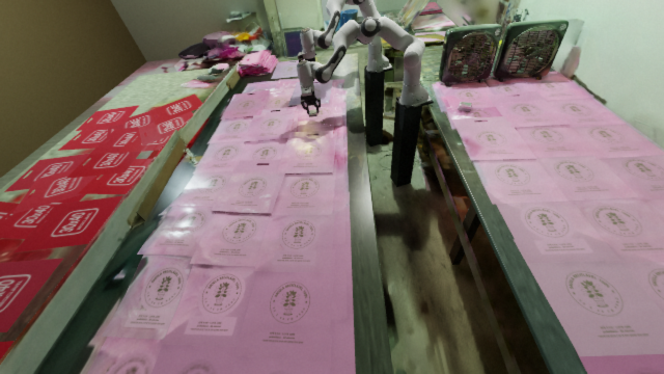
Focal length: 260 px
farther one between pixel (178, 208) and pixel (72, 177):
pixel (72, 177)
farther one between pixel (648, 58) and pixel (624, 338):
pixel (648, 58)
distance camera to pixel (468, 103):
1.7 m
